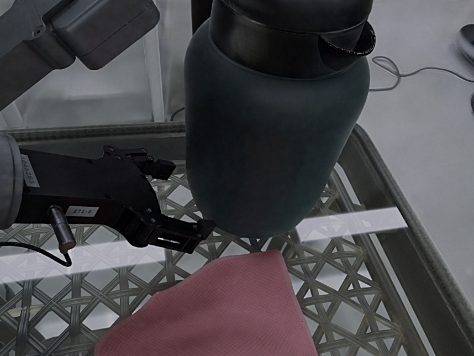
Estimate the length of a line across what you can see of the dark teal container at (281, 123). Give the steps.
True size ≈ 12.2 cm
Edge pixels: (185, 114), (351, 131)
Size in the image = sqrt((351 - 185)^2 + (131 - 114)^2) = 167 px
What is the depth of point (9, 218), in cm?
19.8
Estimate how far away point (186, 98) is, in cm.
26.2
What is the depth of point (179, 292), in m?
0.306
